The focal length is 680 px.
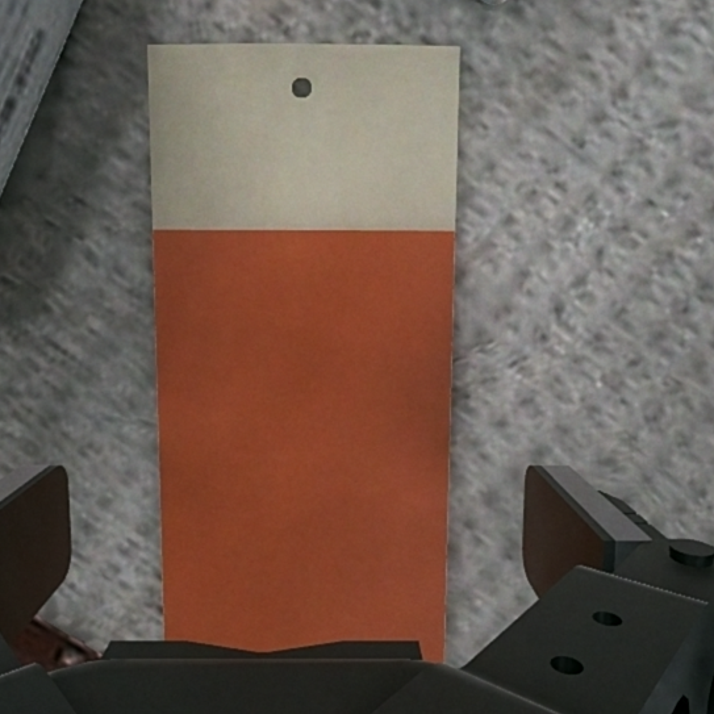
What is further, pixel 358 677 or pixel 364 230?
pixel 364 230

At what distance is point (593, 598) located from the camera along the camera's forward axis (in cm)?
6.4

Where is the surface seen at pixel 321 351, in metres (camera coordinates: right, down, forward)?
(-0.008, -0.001, 0.154)

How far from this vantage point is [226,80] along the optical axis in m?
0.145

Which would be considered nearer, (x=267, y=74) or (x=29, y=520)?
(x=29, y=520)

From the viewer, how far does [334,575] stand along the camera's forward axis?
162 millimetres

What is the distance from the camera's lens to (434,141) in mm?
149

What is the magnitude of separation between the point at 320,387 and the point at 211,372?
0.98 inches

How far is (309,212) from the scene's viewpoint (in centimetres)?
15.0

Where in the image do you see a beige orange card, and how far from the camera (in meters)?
(263, 249), 0.150 meters

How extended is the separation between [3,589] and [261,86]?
0.354 feet

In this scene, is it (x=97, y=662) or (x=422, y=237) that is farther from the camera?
(x=422, y=237)

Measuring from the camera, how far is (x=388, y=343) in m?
0.155

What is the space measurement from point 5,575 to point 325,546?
0.075 metres

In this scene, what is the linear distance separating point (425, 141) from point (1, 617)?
0.120 metres

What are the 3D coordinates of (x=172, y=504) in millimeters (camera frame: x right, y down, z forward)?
(-43, 34, 159)

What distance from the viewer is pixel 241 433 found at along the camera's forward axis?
0.157 metres

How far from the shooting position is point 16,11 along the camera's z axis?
12.3cm
